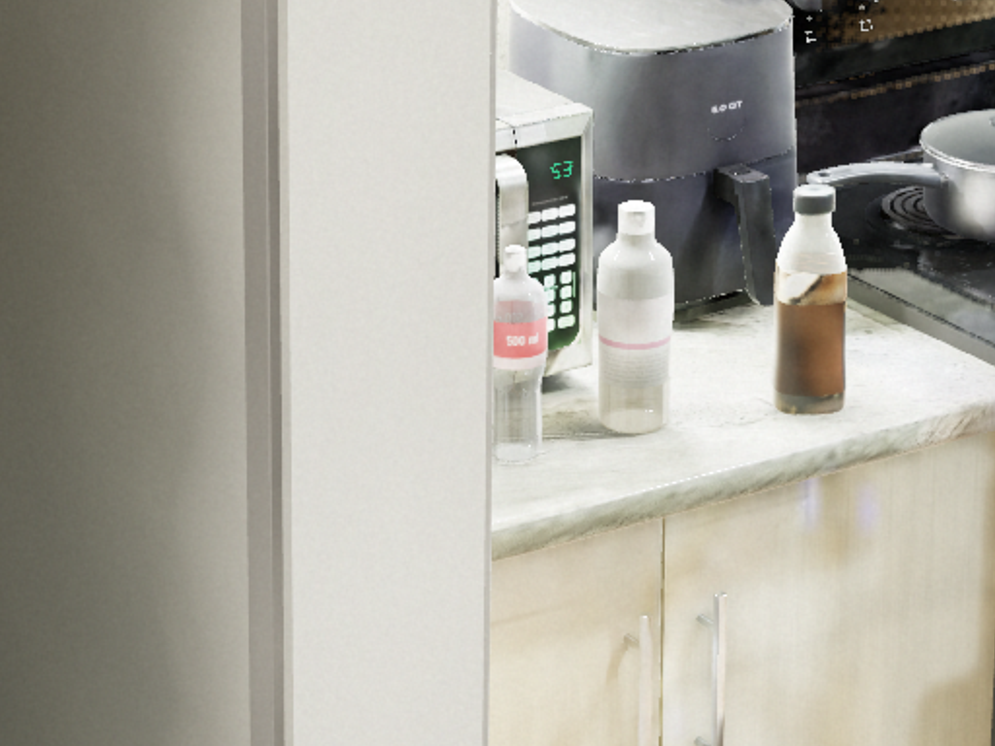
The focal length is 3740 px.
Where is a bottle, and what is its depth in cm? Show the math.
Position in the image: (632, 259)
Endpoints: (635, 202), (635, 433)
Size in the image = 433 - 202 = 231 px
Physical size ≈ 21.9 cm
Distance from the camera = focal length * physical size / size in the image = 3740 * 21.9 / 231 = 354.6 cm
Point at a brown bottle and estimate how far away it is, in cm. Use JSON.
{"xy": [813, 391], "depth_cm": 350.2}
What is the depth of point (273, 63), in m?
2.560
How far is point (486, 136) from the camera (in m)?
2.645
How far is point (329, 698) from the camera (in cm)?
272.9
